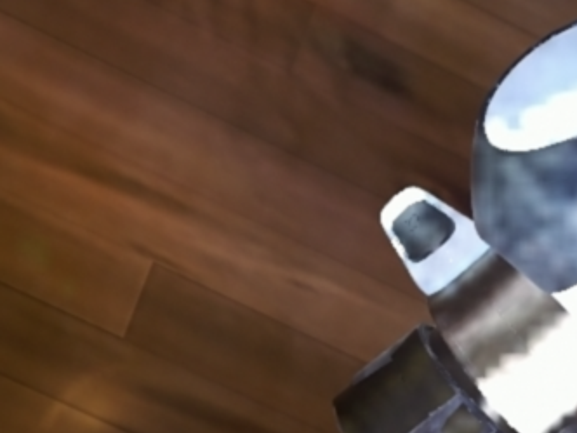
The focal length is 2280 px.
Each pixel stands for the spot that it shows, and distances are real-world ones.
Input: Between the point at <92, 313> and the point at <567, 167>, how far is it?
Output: 0.78 meters
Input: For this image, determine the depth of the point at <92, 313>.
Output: 1.47 meters
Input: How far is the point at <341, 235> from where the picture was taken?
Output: 1.55 meters
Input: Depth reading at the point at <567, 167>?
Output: 0.72 meters
